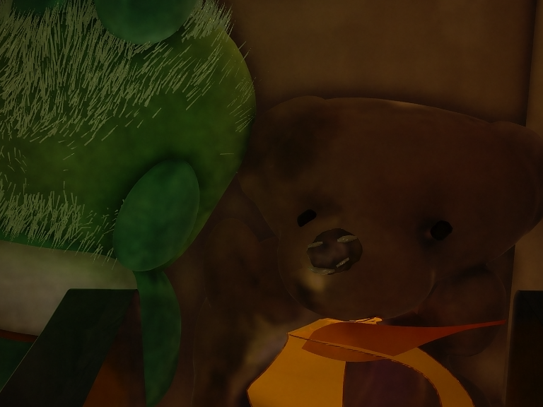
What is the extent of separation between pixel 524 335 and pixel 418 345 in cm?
2.6

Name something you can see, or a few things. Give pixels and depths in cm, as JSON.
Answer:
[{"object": "brown toy", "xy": [313, 297], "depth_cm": 11.0}]

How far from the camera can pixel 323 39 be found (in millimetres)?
128

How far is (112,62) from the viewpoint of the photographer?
4.15 inches

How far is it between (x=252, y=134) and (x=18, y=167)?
0.106 feet

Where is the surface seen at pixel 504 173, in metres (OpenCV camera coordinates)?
(0.032, -0.004, 0.113)

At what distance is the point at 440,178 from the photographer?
0.360 feet

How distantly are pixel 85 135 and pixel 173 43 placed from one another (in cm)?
1.7

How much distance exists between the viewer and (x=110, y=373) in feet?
0.248

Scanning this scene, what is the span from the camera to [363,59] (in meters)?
0.129

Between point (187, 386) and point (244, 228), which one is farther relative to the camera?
point (187, 386)

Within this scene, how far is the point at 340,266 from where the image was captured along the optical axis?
0.350ft

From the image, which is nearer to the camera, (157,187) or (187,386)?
(157,187)

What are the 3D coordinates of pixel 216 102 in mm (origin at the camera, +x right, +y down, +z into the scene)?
(-7, -13, 112)

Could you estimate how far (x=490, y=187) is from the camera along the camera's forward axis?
112mm

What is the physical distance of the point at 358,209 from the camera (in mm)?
110
